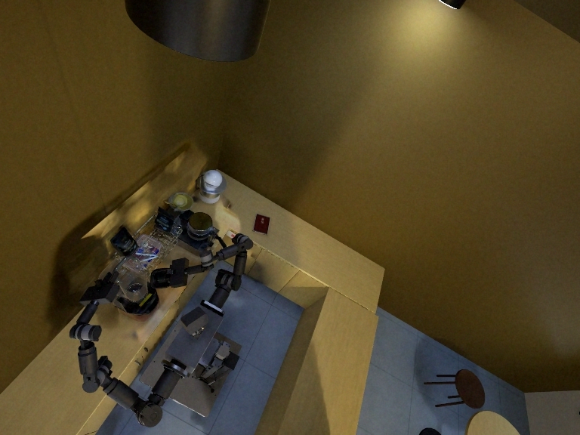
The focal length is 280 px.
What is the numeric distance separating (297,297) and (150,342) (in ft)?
4.720

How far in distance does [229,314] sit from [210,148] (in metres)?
1.630

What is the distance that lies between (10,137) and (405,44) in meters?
1.780

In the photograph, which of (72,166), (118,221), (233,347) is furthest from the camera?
(233,347)

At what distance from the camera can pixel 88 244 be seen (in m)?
1.496

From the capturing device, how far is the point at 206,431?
2.261 meters

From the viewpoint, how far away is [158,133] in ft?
5.031

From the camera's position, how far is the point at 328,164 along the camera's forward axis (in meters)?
2.287

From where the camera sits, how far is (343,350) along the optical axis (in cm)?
229.9

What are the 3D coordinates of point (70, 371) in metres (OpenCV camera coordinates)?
(-1.299, 0.910, 1.649)

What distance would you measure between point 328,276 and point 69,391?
1984mm

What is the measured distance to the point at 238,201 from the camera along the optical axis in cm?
273.3

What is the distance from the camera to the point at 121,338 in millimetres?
1820

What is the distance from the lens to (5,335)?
1.285 m

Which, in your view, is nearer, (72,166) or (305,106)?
(72,166)

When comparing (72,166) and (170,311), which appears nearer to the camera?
(72,166)

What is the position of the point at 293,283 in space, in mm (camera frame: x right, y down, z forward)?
(34, 663, 2797)
